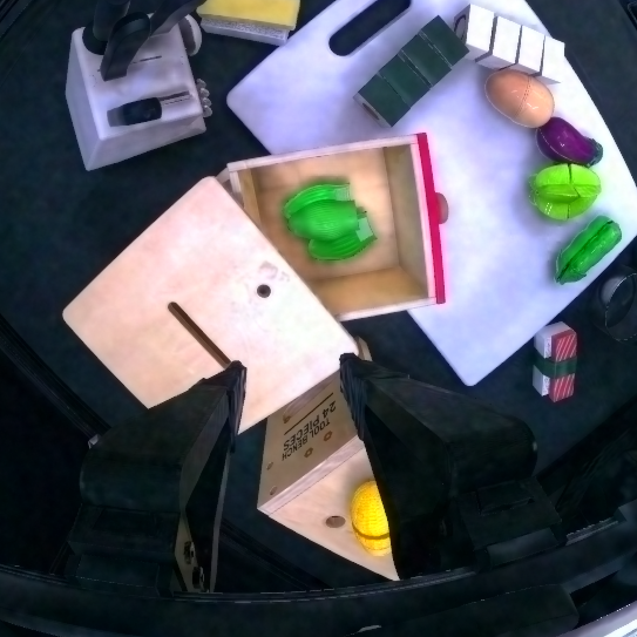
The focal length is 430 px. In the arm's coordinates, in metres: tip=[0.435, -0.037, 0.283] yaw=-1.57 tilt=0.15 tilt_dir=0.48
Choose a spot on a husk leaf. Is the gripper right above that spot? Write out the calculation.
Husk leaf: pixel (334, 246)
Spot straight below the gripper: (296, 237)
Gap right in the image ≈ 0.032 m
Gap up in the image ≈ -0.008 m
Image right, in the arm's axes = (cos(yaw), sin(yaw)) = (cos(-1.57), sin(-1.57)) = (0.001, -1.000)
Image up, in the arm's axes = (-sin(yaw), cos(yaw)) = (1.000, 0.001)
Move = gap right × image right + gap up × image up = 0.032 × (0.001, -1.000) + (-0.008) × (1.000, 0.001) = (-0.008, -0.032) m
Target = tip + move = (0.435, -0.037) + (-0.008, -0.032) = (0.427, -0.069) m
Length of the move = √((-0.008)² + (-0.032)²) = 0.033 m
Lined up (within 0.02 m)? 0.033 ≥ 0.02, so no
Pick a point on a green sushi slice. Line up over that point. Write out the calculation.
Green sushi slice: pixel (397, 72)
Spot straight below the gripper: (296, 237)
Gap right in the image ≈ 0.077 m
Gap up in the image ≈ 0.131 m
Image right, in the arm's axes = (cos(yaw), sin(yaw)) = (cos(-1.57), sin(-1.57)) = (0.001, -1.000)
Image up, in the arm's axes = (-sin(yaw), cos(yaw)) = (1.000, 0.001)
Move = gap right × image right + gap up × image up = 0.077 × (0.001, -1.000) + 0.131 × (1.000, 0.001) = (0.131, -0.077) m
Target = tip + move = (0.435, -0.037) + (0.131, -0.077) = (0.566, -0.114) m
Length of the move = √(0.131² + (-0.077)²) = 0.152 m
Lined up before the move (within 0.02 m)? 0.152 ≥ 0.02, so no
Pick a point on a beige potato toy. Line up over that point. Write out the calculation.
Beige potato toy: pixel (536, 92)
Spot straight below the gripper: (296, 237)
Gap right in the image ≈ 0.193 m
Gap up in the image ≈ 0.126 m
Image right, in the arm's axes = (cos(yaw), sin(yaw)) = (cos(-1.57), sin(-1.57)) = (0.001, -1.000)
Image up, in the arm's axes = (-sin(yaw), cos(yaw)) = (1.000, 0.001)
Move = gap right × image right + gap up × image up = 0.193 × (0.001, -1.000) + 0.126 × (1.000, 0.001) = (0.126, -0.193) m
Target = tip + move = (0.435, -0.037) + (0.126, -0.193) = (0.561, -0.230) m
Length of the move = √(0.126² + (-0.193)²) = 0.230 m
Lined up before the move (within 0.02 m)? 0.230 ≥ 0.02, so no
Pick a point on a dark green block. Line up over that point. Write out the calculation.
Dark green block: pixel (436, 29)
Spot straight below the gripper: (296, 237)
Gap right in the image ≈ 0.110 m
Gap up in the image ≈ 0.167 m
Image right, in the arm's axes = (cos(yaw), sin(yaw)) = (cos(-1.57), sin(-1.57)) = (0.001, -1.000)
Image up, in the arm's axes = (-sin(yaw), cos(yaw)) = (1.000, 0.001)
Move = gap right × image right + gap up × image up = 0.110 × (0.001, -1.000) + 0.167 × (1.000, 0.001) = (0.167, -0.110) m
Target = tip + move = (0.435, -0.037) + (0.167, -0.110) = (0.602, -0.147) m
Length of the move = √(0.167² + (-0.110)²) = 0.200 m
Lined up before the move (within 0.02 m)? 0.200 ≥ 0.02, so no
